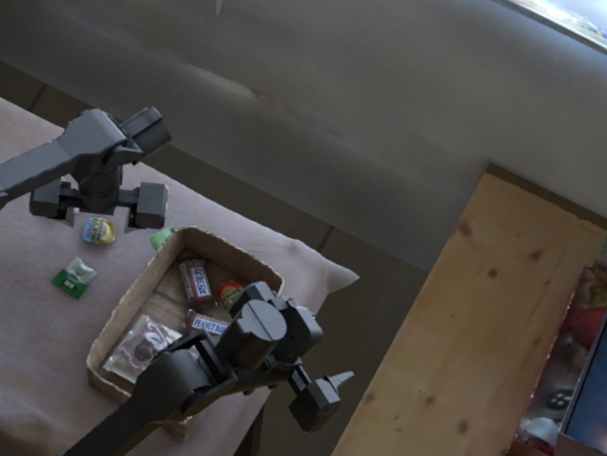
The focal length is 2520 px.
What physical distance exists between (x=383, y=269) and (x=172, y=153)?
16.86 inches

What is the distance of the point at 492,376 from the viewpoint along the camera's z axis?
148.76 inches

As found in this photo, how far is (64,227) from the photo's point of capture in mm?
3562

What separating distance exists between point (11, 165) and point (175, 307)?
392 mm

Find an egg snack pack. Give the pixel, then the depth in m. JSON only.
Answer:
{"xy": [100, 236], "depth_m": 3.538}

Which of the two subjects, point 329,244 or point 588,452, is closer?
point 588,452

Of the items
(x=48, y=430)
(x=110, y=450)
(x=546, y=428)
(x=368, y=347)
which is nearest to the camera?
(x=110, y=450)

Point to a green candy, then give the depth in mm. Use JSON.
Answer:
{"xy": [86, 273], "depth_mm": 3523}

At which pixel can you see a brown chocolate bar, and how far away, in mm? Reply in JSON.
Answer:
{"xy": [199, 282], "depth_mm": 3507}

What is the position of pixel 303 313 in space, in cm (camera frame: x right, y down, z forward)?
(-0.1, 10.0, 294.6)

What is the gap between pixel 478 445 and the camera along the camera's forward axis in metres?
3.73

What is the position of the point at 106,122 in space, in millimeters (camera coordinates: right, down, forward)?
(-258, -138, 3304)

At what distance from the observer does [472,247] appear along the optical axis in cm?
387.5

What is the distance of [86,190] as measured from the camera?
339.6 centimetres

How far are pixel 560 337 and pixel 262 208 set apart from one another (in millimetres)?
815

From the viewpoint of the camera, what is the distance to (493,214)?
3903 mm

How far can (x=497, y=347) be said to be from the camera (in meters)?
3.80

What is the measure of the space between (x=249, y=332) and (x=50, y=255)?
754 millimetres

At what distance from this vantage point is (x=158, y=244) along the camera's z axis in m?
3.55

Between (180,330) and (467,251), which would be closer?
(180,330)
